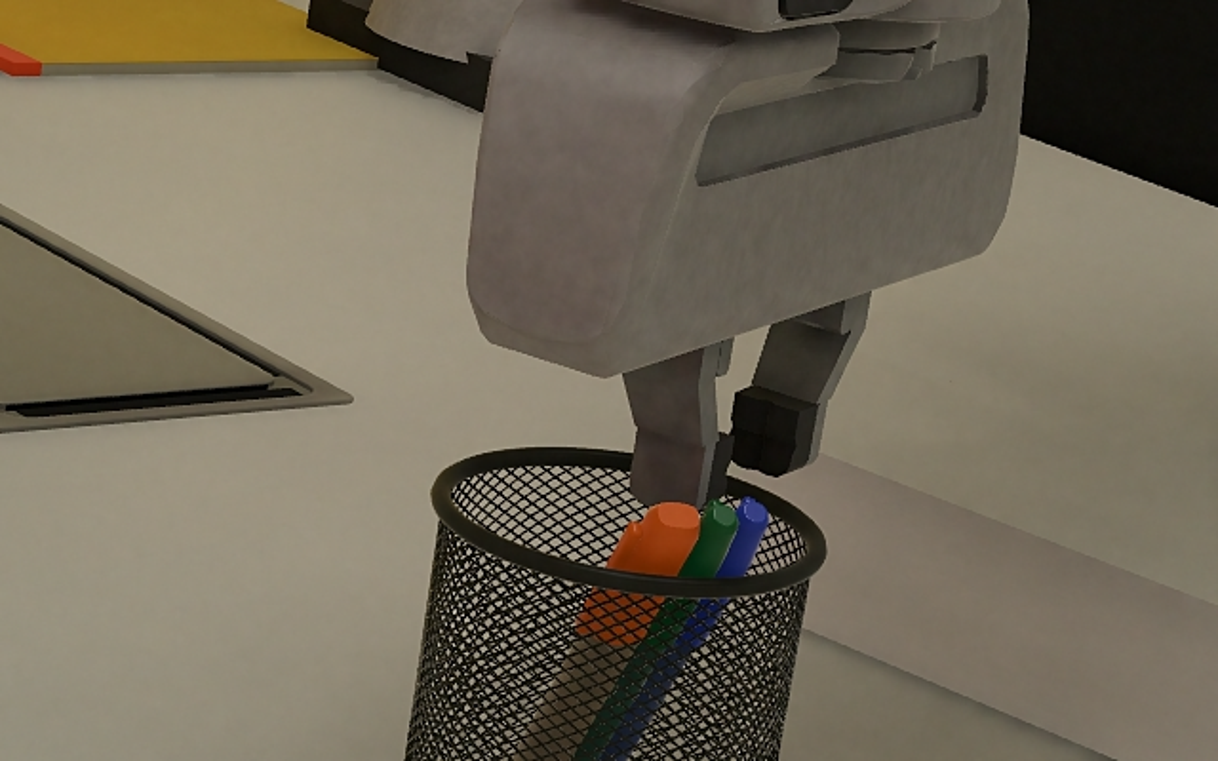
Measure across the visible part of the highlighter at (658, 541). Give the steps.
Real size: about 1.5 cm
Opposite edges: (628, 525), (686, 557)
Apparent size = sqrt((686 - 628)^2 + (557 - 525)^2) = 66 px
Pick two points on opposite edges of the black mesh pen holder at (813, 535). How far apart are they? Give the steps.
Real size: about 8.3 cm
Opposite edges: (428, 597), (800, 634)
Apparent size = sqrt((800 - 428)^2 + (634 - 597)^2) = 374 px
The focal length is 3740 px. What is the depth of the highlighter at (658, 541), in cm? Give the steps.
Depth = focal length * real size / apparent size = 3740 * 1.5 / 66 = 85.0 cm
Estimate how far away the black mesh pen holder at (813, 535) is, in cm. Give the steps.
Depth = focal length * real size / apparent size = 3740 * 8.3 / 374 = 83.0 cm
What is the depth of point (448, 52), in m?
1.670
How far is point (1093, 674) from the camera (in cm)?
102.4
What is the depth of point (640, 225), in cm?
76.2
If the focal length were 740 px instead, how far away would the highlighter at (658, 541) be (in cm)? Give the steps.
Depth = focal length * real size / apparent size = 740 * 1.5 / 66 = 16.8 cm
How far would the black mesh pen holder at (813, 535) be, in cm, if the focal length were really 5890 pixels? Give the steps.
Depth = focal length * real size / apparent size = 5890 * 8.3 / 374 = 130.7 cm
